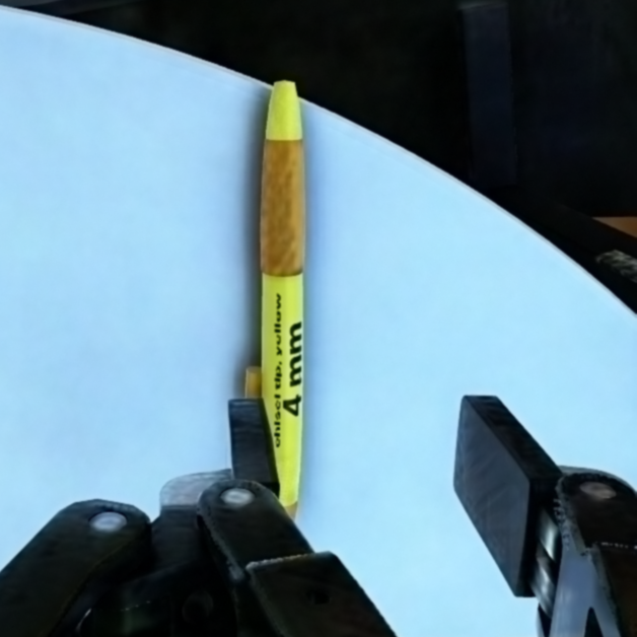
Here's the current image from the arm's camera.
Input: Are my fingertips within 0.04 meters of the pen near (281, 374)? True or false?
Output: false
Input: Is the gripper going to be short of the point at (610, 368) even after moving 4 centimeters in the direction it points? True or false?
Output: true
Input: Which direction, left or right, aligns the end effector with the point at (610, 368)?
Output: I'm going with right.
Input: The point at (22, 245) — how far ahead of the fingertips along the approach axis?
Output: Approx. 2.9 inches.
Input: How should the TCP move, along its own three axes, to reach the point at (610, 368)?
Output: The fingertips will meet the point at (610, 368) after a gripper-frame move of 3.6 inches right, 0.7 inches down and 2.9 inches forward.
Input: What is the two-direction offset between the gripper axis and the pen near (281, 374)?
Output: The gripper should go 0.3 inches left and 0.5 inches down.
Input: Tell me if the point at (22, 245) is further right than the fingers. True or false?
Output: false
